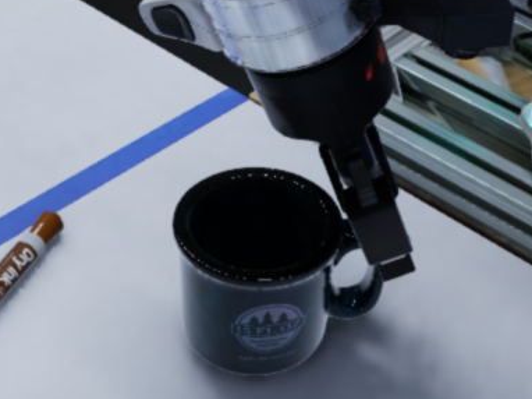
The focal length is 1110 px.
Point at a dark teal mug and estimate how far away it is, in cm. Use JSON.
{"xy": [276, 300], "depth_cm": 65.7}
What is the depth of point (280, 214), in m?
0.726
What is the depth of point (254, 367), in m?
0.697
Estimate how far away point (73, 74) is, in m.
0.930
